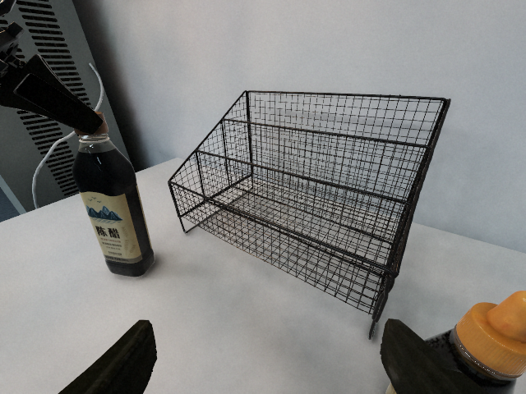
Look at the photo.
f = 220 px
In the real scene, the dark vinegar bottle near (100,159) and the black wire rack near (395,250) are separated by 36.6 cm, point to point.
The true length of the dark vinegar bottle near (100,159), not its pixel size, is 21.4 cm.
The distance from the camera to the dark vinegar bottle near (100,159) comes out to 26.3 cm.
